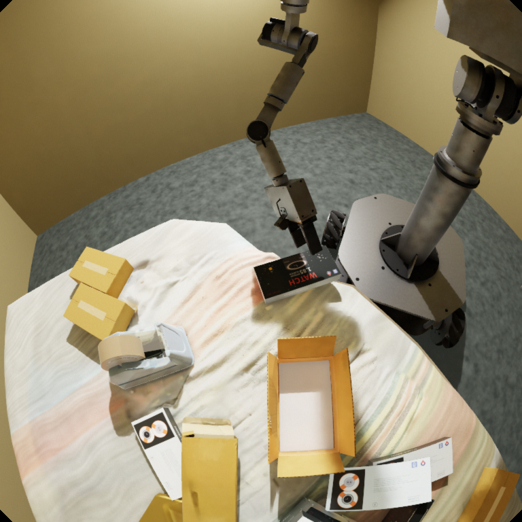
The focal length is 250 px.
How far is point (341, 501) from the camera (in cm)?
28.7
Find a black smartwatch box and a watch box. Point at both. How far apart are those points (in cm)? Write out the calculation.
Black smartwatch box: at (311, 271), depth: about 60.2 cm
Watch box: at (408, 484), depth: about 26.0 cm
Difference in the image plane: about 40.5 cm
Depth difference = 60.2 - 26.0 = 34.2 cm
Distance = sqrt(difference in the image plane^2 + depth difference^2) = sqrt(40.5^2 + 34.2^2) = 53.0 cm
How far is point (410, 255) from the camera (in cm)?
72.8
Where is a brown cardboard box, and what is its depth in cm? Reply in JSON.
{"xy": [95, 304], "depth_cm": 56.2}
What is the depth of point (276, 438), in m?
0.372
